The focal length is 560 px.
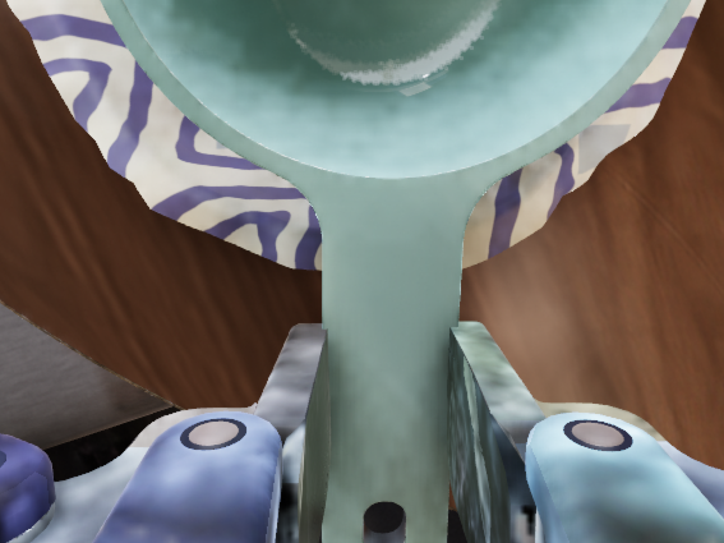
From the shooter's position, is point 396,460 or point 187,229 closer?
point 396,460

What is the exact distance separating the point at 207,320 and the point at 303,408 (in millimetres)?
110

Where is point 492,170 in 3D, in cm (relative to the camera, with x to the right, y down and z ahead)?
(1.9, -1.5, 8.1)

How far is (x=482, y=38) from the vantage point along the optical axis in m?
0.12

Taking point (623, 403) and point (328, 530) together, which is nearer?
point (328, 530)

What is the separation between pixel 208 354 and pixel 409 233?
0.10 metres

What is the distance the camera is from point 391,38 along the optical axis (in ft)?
0.41

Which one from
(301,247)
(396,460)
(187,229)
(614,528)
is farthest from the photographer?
(187,229)

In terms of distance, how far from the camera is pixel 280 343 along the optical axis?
0.16 meters

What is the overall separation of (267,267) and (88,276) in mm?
52

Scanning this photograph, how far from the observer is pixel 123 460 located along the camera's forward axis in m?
0.06

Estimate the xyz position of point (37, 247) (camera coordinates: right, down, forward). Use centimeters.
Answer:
(-9.4, -0.7, 16.2)

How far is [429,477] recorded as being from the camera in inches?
3.74

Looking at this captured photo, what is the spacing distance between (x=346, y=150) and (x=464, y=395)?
5.4 centimetres

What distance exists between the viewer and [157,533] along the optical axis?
0.04m

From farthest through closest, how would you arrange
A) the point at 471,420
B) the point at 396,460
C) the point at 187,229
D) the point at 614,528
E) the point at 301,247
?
1. the point at 187,229
2. the point at 301,247
3. the point at 396,460
4. the point at 471,420
5. the point at 614,528

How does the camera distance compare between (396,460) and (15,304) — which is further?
(15,304)

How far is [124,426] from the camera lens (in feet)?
4.08

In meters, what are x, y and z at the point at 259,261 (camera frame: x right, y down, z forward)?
(-0.030, -0.003, 0.161)

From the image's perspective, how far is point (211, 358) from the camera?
16.5 centimetres

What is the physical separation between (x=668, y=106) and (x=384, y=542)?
135 mm

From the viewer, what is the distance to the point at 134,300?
16.3 centimetres

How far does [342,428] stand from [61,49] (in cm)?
9.9
